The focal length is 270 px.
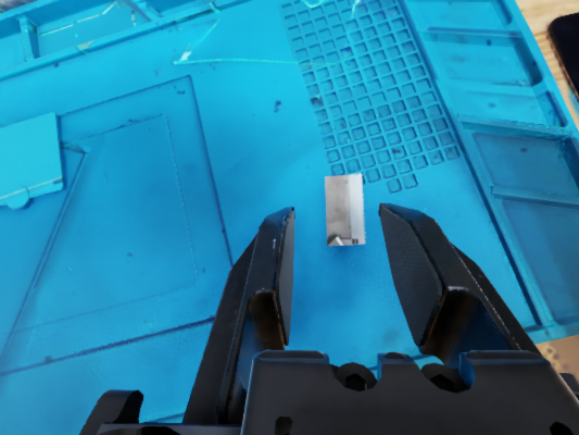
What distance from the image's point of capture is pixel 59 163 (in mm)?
154

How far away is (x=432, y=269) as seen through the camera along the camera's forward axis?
6.3cm

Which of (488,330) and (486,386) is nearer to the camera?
(486,386)

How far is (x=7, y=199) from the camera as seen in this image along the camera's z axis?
15.3cm

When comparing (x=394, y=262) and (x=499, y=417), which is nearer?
(x=499, y=417)

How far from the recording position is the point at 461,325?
62mm

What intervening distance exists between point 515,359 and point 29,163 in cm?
22.1

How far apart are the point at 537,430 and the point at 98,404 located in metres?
0.06

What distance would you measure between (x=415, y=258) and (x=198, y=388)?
6.0 cm

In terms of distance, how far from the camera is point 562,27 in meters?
0.14

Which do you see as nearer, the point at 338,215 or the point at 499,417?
the point at 499,417

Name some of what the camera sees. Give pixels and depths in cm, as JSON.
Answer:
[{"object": "silver metal blade", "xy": [349, 186], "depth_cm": 13.3}]

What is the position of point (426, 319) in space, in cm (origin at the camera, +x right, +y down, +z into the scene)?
(3.5, 2.6, 6.7)

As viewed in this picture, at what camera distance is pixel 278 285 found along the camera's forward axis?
64mm

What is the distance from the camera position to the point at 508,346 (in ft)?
0.15

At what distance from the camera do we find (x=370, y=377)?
0.03 m

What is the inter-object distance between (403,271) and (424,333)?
19 millimetres

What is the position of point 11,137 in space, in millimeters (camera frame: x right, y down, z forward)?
(-164, -48, 160)
